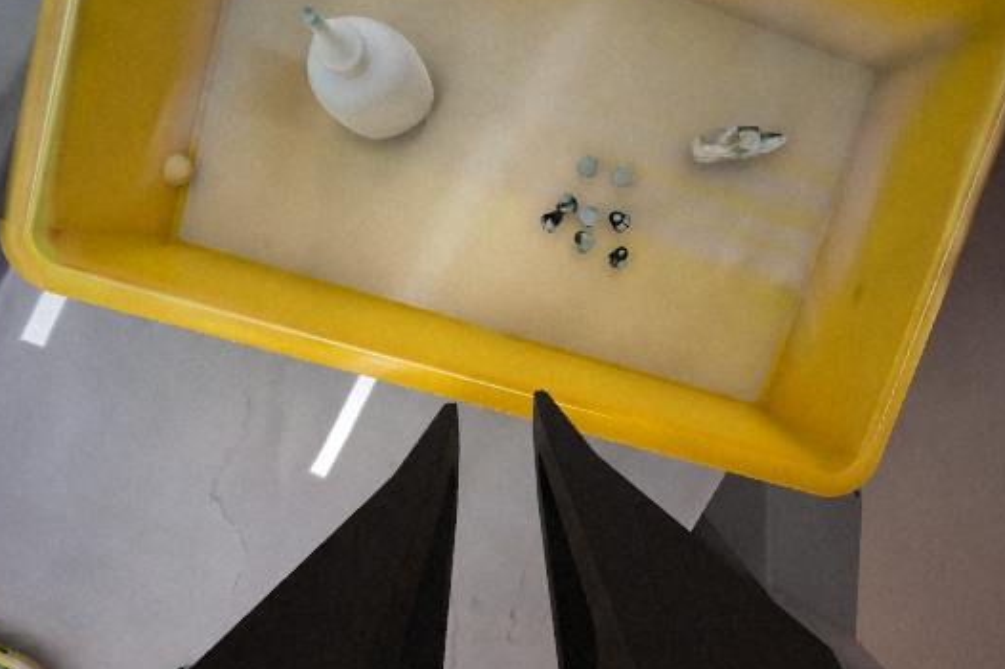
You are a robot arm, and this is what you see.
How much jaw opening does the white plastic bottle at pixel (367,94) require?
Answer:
47 mm
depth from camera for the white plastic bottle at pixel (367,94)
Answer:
171 mm
